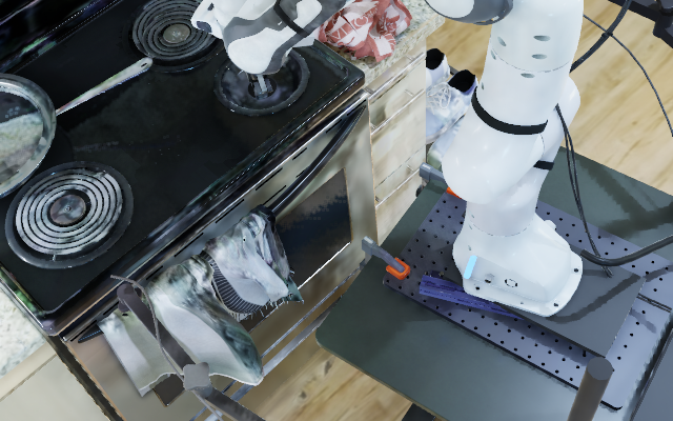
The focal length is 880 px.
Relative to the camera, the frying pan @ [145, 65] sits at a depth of 1.61 m.
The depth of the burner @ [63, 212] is 1.57 m.
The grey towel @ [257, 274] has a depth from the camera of 1.63 m.
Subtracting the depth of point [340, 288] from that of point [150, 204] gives -0.62 m.
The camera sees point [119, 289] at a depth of 1.42 m.
